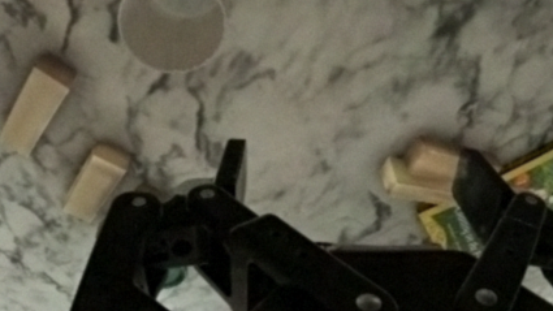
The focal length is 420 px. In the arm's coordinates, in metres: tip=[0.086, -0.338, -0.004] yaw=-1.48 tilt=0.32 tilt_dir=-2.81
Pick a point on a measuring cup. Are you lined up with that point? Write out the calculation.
Measuring cup: at (173, 14)
Where the gripper would land: (324, 53)
Error right in the picture ≈ -0.082 m
Error up in the picture ≈ 0.026 m
Picture right, in the arm's axes = (cos(yaw), sin(yaw)) = (cos(-1.48), sin(-1.48)) = (0.091, -0.996)
Picture up, in the arm's axes = (-sin(yaw), cos(yaw)) = (0.996, 0.091)
Move = error right × picture right + error up × picture up = -0.082 × (0.091, -0.996) + 0.026 × (0.996, 0.091) = (0.018, 0.084) m
New position = tip + move = (0.086, -0.338) + (0.018, 0.084) = (0.104, -0.254) m
Length of the move = √(0.018² + 0.084²) = 0.086 m
Lined up (within 0.02 m)? 0.086 ≥ 0.02, so no
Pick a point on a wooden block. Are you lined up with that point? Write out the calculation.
Wooden block: at (392, 167)
Where the gripper would land: (324, 53)
Error right in the picture ≈ 0.054 m
Error up in the picture ≈ -0.080 m
Picture right, in the arm's axes = (cos(yaw), sin(yaw)) = (cos(-1.48), sin(-1.48)) = (0.091, -0.996)
Picture up, in the arm's axes = (-sin(yaw), cos(yaw)) = (0.996, 0.091)
Move = error right × picture right + error up × picture up = 0.054 × (0.091, -0.996) + (-0.080) × (0.996, 0.091) = (-0.075, -0.061) m
New position = tip + move = (0.086, -0.338) + (-0.075, -0.061) = (0.011, -0.399) m
Length of the move = √((-0.075)² + (-0.061)²) = 0.097 m
Lined up (within 0.02 m)? 0.097 ≥ 0.02, so no
